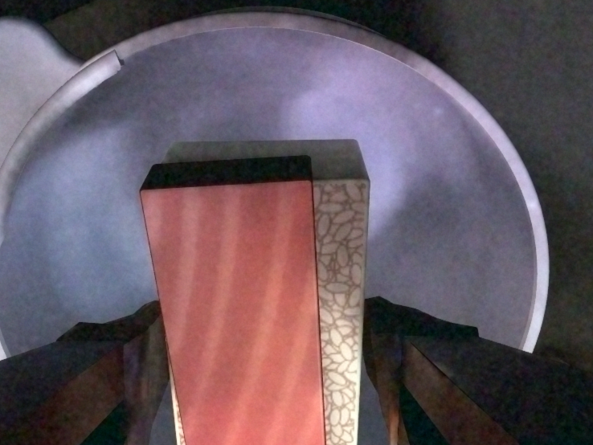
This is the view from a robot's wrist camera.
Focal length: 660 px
Out of the spot at (27, 8) and the toy salmon slice at pixel (242, 390), which one is the farther away? the spot at (27, 8)
Guess how far the spot at (196, 249) is from the lens. Roughly is fine. approx. 0.10 m
Is the spot at (70, 342) nearer than 0.06 m to the camera or not? (Y/N) N
